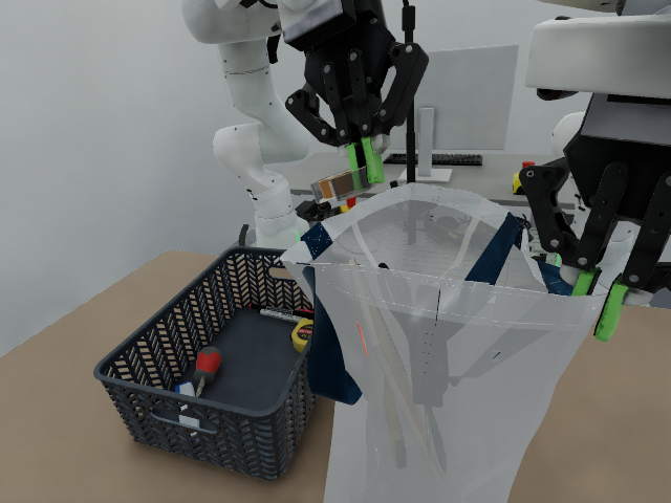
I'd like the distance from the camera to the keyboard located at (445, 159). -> Roughly 159.3 cm.
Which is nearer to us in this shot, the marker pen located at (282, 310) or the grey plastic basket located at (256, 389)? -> The grey plastic basket.
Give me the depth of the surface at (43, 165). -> Roughly 165.3 cm.
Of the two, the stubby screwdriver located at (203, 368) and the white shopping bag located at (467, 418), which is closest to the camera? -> The white shopping bag.
